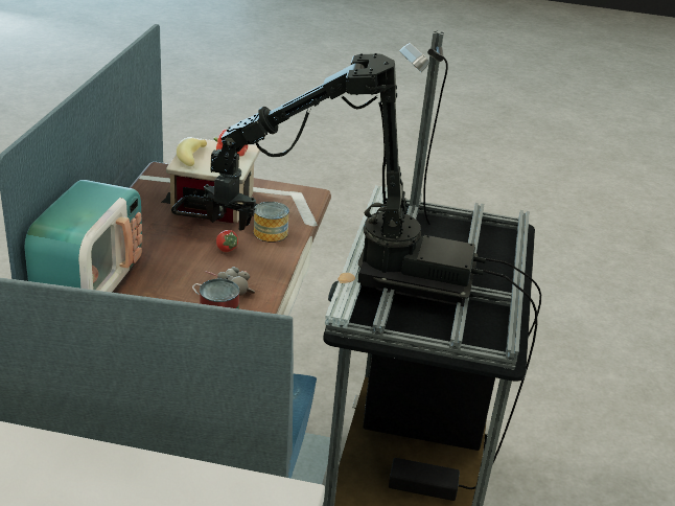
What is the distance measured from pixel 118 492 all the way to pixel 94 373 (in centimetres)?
36.6

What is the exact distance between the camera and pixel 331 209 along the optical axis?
127.34 inches

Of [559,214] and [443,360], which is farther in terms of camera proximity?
[559,214]

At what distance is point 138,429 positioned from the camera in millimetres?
1543

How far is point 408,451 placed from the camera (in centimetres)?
203.0

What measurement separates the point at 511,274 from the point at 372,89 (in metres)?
0.53

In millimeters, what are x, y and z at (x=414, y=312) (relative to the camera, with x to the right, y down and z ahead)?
(137, 105, 1671)

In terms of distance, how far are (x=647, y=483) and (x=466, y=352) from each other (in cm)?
94.1

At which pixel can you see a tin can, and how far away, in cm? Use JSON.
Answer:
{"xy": [277, 215], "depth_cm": 175.4}

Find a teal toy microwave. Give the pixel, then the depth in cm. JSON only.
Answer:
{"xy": [103, 251], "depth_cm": 154.1}

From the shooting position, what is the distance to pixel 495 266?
71.79 inches

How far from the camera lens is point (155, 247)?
1.72 meters

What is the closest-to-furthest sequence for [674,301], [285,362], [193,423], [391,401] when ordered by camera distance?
[285,362], [193,423], [391,401], [674,301]

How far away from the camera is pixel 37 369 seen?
149.0cm

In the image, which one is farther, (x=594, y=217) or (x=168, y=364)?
(x=594, y=217)

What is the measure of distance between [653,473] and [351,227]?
50.93 inches

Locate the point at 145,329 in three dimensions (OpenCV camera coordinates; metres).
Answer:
(-0.284, 0.114, 1.389)

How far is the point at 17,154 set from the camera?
4.645ft

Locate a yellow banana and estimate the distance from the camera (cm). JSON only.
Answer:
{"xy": [185, 158], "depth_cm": 177.2}

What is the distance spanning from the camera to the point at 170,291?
5.283 ft
